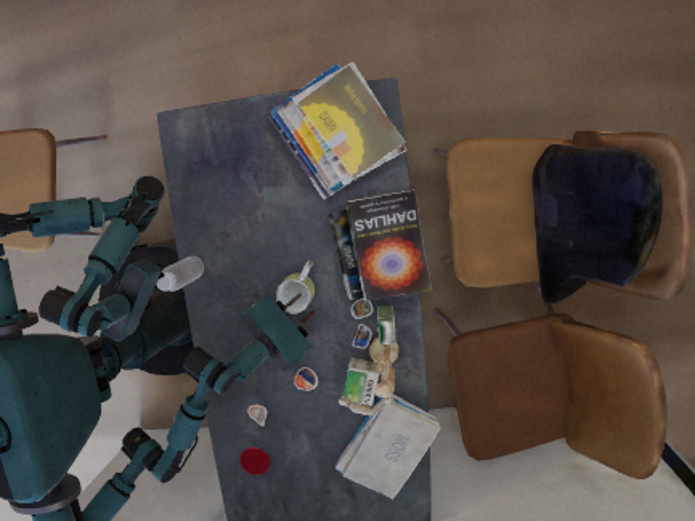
Is it more than 3 m from the camera to the yellow sun book at pixel (347, 113)? (yes/no)
No
Say the depth of the dark flower book at pixel (394, 238). Roughly is fine.
1.3 m
What's the depth of the chair at pixel (538, 371) in this frame? Roughly is fine.
1.7 m
Can you tell me which is farther away, the spot at (392, 440) or the spot at (464, 234)?
The spot at (464, 234)
is the navy cloth at pixel (575, 197) closer than 2.1 m to the camera
(yes/no)
Yes
From the camera, how far is the spot at (169, 80)? Roughly is fine.
2.1 m
Compare the depth of the spot at (18, 478) and the spot at (169, 153); which is closer to the camera?
The spot at (18, 478)
distance from camera to the pale book at pixel (387, 436)? Roughly is fine.
1.4 m
